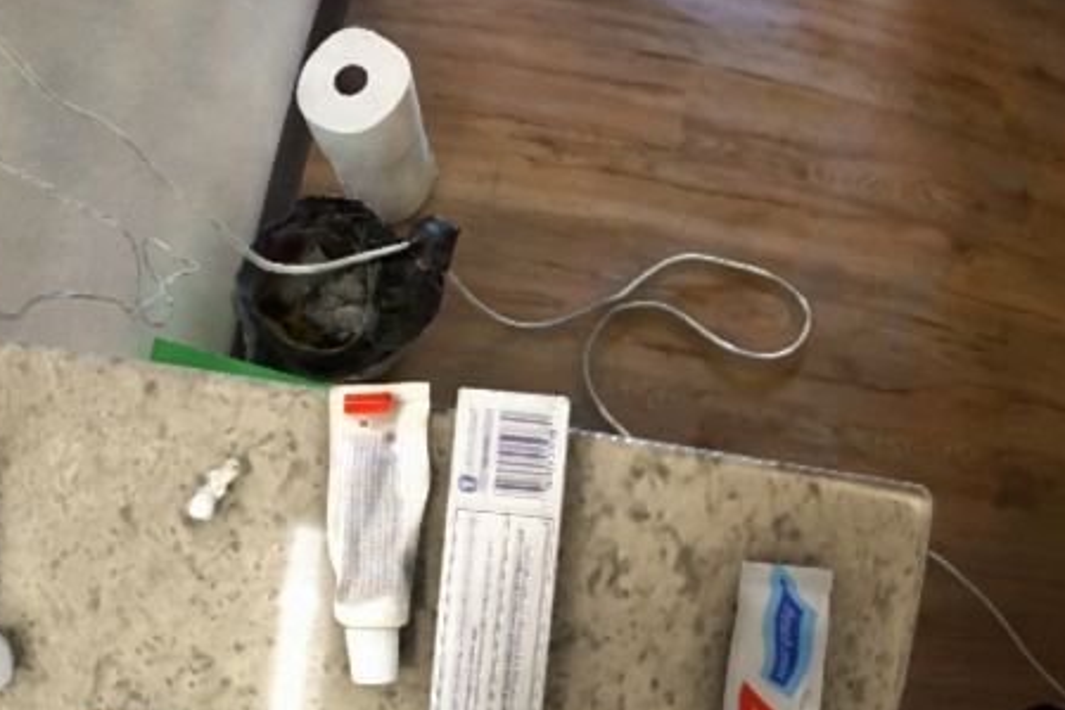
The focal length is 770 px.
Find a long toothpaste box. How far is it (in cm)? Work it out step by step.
Location: (489, 442)
Edges: (439, 610), (550, 621)
Size in the image = √((550 - 439)² + (621 - 610)²) = 112 px
Physical size ≈ 3.4 cm
Distance = focal length × physical size / size in the image = 770 × 3.4 / 112 = 23.4 cm
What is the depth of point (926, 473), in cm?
110.3
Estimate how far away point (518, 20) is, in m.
1.170
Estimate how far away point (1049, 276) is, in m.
1.124
